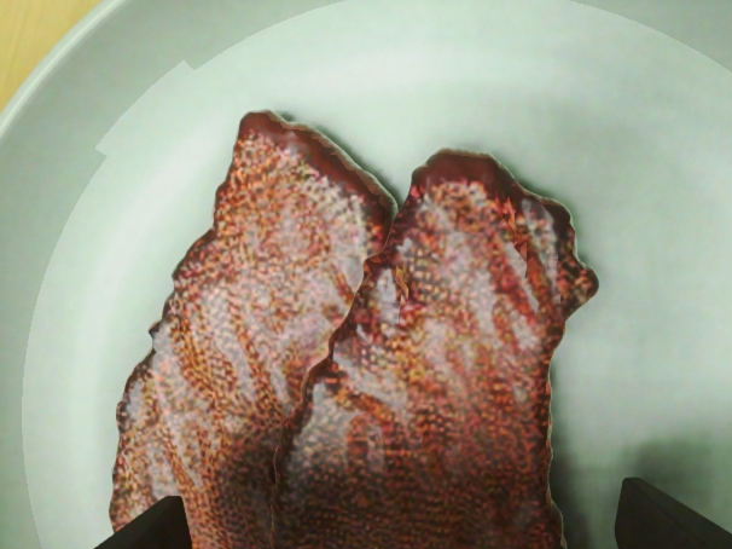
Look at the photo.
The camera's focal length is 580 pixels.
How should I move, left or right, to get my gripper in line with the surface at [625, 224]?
right
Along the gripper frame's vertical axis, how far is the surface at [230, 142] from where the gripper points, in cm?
6.1cm up
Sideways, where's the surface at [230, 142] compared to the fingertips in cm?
3.8cm left
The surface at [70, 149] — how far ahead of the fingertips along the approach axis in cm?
4.2cm
